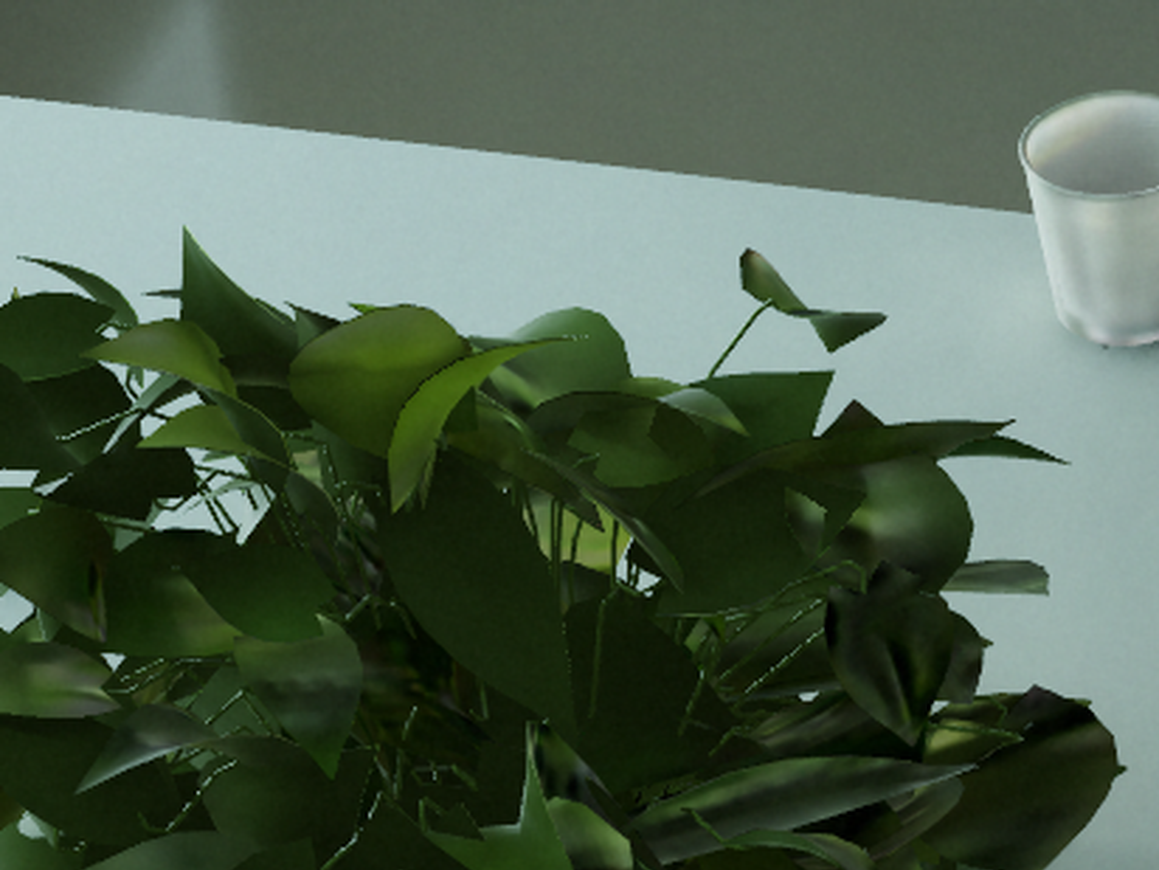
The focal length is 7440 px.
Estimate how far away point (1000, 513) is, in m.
3.083
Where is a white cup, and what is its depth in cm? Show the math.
Location: (1104, 251)
Edge pixels: (1115, 90), (1115, 346)
Apparent size = 346 − 90 = 256 px
Physical size ≈ 11.0 cm
Depth = focal length × physical size / apparent size = 7440 × 11.0 / 256 = 319.7 cm
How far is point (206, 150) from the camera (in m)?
3.333
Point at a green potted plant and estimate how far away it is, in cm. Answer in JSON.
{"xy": [291, 862], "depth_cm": 253.2}
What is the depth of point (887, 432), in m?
2.624
